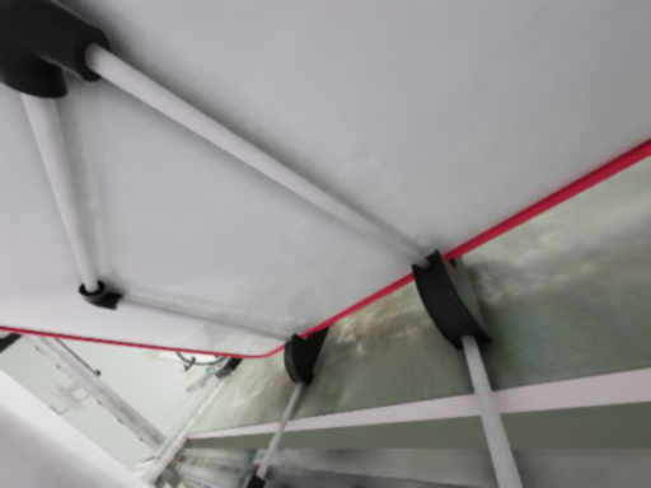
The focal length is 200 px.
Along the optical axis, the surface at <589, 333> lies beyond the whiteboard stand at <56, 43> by 2.4 cm.
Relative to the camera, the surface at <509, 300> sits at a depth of 9.5 cm.
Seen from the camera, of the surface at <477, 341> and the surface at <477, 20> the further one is the surface at <477, 341>.
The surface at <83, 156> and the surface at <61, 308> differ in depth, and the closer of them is the surface at <83, 156>.
